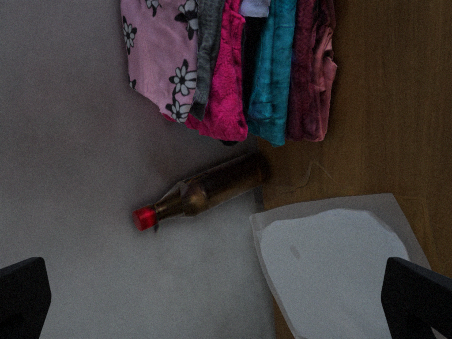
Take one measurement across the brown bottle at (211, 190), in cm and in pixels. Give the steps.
Actual size: about 5.6 cm
Edge pixels: (203, 171), (218, 205)
Size in the image = sqrt((218 - 203)^2 + (205 - 171)^2) = 37 px
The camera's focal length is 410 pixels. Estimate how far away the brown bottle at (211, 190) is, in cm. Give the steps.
Distance = focal length * actual size / size in the image = 410 * 5.6 / 37 = 62.1 cm
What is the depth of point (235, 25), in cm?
41.8
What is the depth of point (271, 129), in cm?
49.1
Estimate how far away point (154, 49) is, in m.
0.457
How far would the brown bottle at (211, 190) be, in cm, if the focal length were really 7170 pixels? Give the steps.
Distance = focal length * actual size / size in the image = 7170 * 5.6 / 37 = 1085.2 cm
